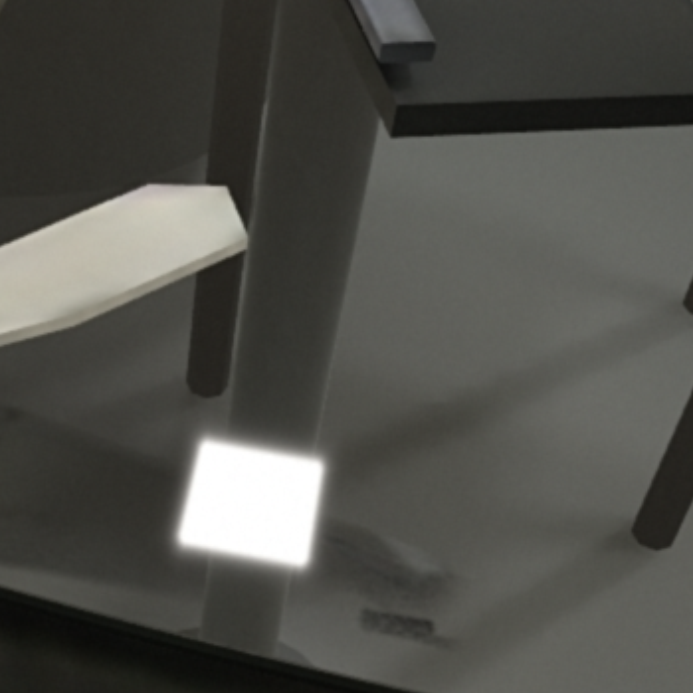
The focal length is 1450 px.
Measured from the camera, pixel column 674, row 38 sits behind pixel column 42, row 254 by 7.7 centimetres.
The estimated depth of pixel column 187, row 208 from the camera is 27.7 centimetres.
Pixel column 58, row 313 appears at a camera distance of 25.1 centimetres.
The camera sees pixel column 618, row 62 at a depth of 32.8 centimetres.
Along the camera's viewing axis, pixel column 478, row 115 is 31.1 centimetres out.
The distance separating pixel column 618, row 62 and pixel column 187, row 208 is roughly 11.1 centimetres.
